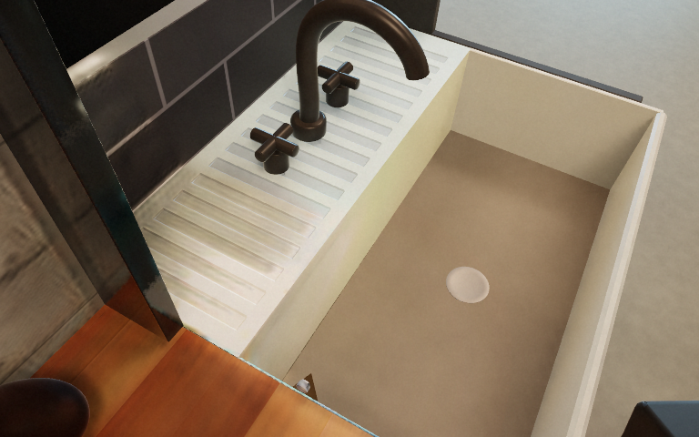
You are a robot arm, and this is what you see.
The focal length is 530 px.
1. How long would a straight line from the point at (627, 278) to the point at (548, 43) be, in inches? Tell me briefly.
roughly 31 inches
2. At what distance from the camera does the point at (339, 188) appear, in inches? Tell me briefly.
Depth: 14 inches.
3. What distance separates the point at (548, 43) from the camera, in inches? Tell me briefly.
Somewhere near 58 inches.
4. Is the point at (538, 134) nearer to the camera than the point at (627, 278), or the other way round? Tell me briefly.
The point at (538, 134) is nearer.
